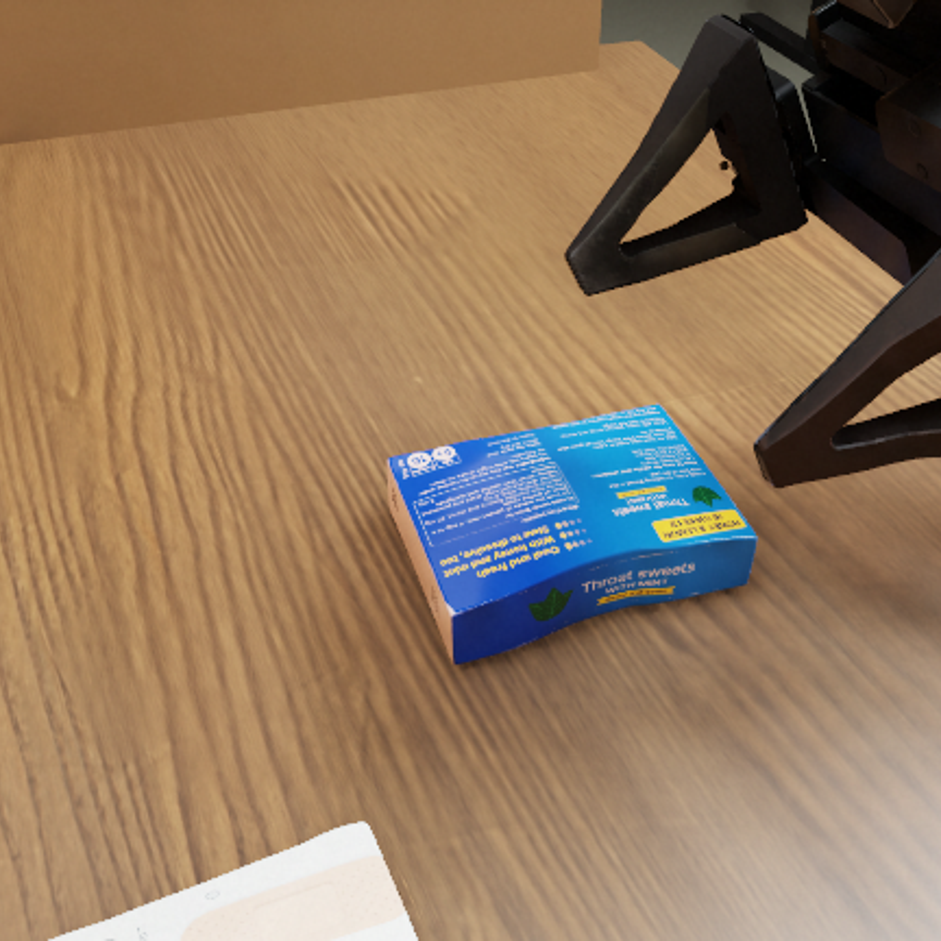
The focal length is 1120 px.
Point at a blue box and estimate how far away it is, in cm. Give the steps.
Position in the image: (597, 515)
Edge pixels: (414, 564), (716, 479)
Apparent size = √((716 − 414)² + (564 − 479)²) = 314 px
Physical size ≈ 11.3 cm
Distance from the camera = focal length × physical size / apparent size = 1120 × 11.3 / 314 = 40.3 cm
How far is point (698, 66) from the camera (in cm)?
31.0
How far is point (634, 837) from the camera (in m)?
0.329
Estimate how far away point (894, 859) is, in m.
0.331
